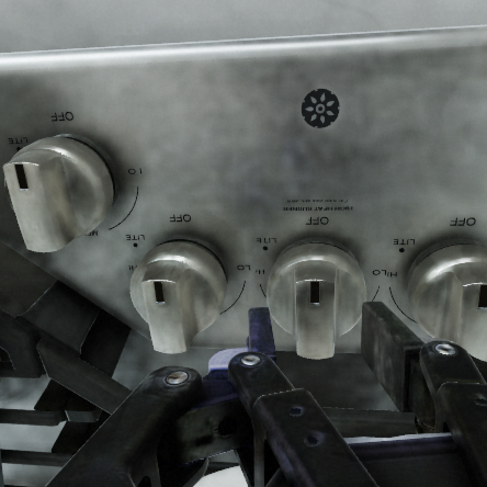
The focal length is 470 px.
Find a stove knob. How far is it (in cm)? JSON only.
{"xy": [321, 280], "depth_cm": 17.8}
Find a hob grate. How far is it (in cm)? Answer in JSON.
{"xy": [52, 323], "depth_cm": 23.0}
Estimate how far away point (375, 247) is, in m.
0.210
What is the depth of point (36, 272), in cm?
28.1
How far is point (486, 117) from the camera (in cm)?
18.2
